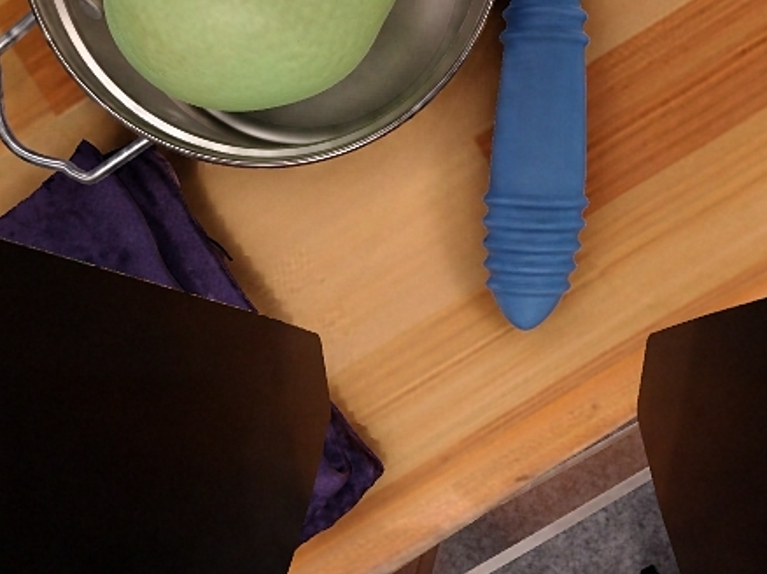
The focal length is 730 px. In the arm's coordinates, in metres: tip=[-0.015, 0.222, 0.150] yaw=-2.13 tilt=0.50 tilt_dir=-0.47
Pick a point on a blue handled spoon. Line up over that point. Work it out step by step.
Blue handled spoon: at (536, 242)
Spot straight below the gripper: (502, 290)
Offset right in the image ≈ 0.008 m
Offset up in the image ≈ 0.012 m
Image right, in the arm's axes = (cos(yaw), sin(yaw)) = (cos(-2.13), sin(-2.13)) = (-0.531, -0.848)
Image up, in the arm's axes = (-sin(yaw), cos(yaw)) = (0.848, -0.531)
Move = offset right * image right + offset up * image up = 0.008 * (-0.531, -0.848) + 0.012 * (0.848, -0.531) = (0.006, -0.013) m
Goal = tip + move = (-0.015, 0.222) + (0.006, -0.013) = (-0.009, 0.209) m
Distance to move = sqrt(0.006^2 + (-0.013)^2) = 0.014 m
Lined up to begin with (within 0.02 m)? 0.014 < 0.02, so yes
